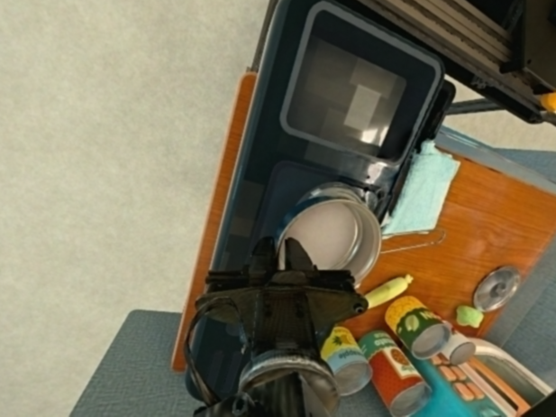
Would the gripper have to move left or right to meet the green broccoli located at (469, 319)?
Right.
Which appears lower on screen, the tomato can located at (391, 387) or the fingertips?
The tomato can located at (391, 387).
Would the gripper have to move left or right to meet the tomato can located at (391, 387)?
Right.
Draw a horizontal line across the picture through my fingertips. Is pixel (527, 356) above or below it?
Below.
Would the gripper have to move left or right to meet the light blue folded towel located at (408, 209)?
Right.
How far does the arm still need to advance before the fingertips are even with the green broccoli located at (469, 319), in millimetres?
113 mm.
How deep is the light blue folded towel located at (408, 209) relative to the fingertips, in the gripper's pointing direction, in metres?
0.092 m.
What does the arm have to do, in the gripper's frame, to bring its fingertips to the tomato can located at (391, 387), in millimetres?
Right: 159 mm, then down: 236 mm, then forward: 30 mm.
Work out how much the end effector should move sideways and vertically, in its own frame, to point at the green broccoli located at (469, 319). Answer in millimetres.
Right: 333 mm, then down: 204 mm.
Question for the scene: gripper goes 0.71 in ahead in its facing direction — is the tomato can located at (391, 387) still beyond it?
Yep.
